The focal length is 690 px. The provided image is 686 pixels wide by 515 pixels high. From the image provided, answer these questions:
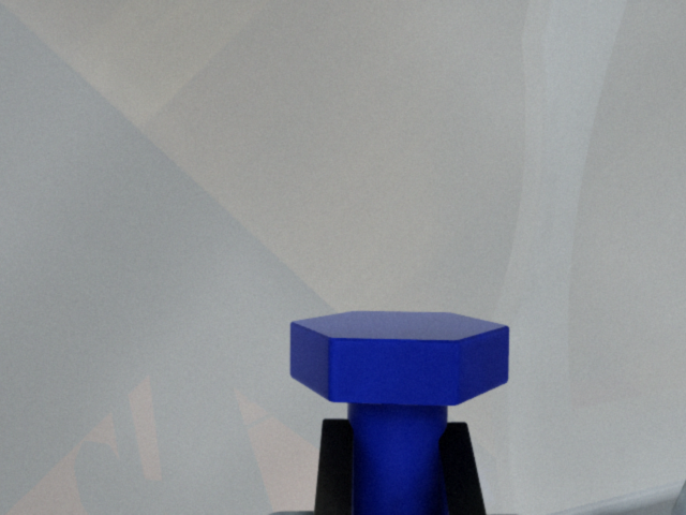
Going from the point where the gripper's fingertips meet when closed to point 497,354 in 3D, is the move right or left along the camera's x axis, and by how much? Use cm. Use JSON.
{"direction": "right", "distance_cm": 2.1}

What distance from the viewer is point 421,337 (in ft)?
0.450

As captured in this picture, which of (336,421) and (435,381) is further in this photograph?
(336,421)

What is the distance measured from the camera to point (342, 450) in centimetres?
14.5

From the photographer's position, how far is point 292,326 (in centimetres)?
15.7

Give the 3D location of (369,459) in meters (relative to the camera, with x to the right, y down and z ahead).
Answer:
(0.006, 0.043, 0.148)

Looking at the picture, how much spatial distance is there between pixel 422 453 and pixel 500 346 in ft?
0.093

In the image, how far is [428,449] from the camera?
0.148m

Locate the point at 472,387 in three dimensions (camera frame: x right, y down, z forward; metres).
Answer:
(0.026, 0.026, 0.139)

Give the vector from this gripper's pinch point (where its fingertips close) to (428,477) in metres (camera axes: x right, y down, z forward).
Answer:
(0.006, 0.001, -0.012)

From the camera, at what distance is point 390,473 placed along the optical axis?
0.147 meters

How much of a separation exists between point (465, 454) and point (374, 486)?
21 mm

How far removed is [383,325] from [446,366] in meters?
0.023

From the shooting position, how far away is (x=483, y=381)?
143mm

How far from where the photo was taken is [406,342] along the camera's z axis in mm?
135

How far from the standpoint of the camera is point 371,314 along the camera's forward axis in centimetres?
17.1

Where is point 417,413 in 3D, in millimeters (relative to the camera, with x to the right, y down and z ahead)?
(16, 33, 146)

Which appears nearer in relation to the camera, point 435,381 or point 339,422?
point 435,381

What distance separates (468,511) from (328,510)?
0.026 meters

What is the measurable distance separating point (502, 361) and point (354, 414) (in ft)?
0.113

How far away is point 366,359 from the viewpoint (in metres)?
0.136

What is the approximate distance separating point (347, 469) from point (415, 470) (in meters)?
0.016

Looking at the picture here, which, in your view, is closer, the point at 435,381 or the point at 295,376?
the point at 435,381

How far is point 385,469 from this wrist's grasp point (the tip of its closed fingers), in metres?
0.014
